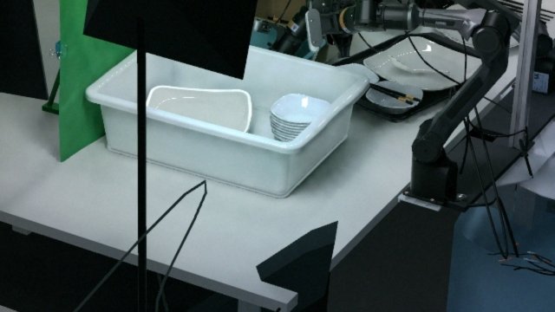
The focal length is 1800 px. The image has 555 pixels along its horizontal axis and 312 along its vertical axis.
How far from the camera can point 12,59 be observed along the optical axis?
11.798 feet

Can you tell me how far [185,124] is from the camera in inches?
149.53

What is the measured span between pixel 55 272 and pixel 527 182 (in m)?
1.534

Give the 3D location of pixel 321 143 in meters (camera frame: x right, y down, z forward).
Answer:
(0.095, -0.027, 3.922)

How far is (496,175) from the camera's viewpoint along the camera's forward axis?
12.849 feet

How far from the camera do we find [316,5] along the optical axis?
416.0 cm

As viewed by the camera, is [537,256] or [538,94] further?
[538,94]

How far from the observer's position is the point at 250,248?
11.937ft

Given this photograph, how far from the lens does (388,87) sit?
13.887 feet

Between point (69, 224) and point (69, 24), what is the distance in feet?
1.420

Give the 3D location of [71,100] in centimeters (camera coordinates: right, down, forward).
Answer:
(-44.4, -11.9, 389.0)

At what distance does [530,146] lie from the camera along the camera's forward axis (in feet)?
13.296

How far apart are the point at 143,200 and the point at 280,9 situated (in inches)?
52.59

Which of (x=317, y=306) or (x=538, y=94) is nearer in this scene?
(x=538, y=94)

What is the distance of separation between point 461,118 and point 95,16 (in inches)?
34.47

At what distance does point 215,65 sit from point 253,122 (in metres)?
0.859

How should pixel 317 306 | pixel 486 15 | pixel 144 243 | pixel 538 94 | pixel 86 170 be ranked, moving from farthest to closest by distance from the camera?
pixel 317 306 > pixel 538 94 > pixel 86 170 > pixel 486 15 > pixel 144 243

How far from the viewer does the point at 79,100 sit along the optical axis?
3.921 m

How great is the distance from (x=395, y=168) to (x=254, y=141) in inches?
14.80

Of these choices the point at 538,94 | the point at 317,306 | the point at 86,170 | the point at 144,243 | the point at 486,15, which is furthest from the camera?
the point at 317,306

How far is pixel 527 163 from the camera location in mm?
3949

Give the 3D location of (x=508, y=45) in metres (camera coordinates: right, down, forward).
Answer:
(0.469, -0.224, 3.658)

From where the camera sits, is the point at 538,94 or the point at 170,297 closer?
the point at 538,94
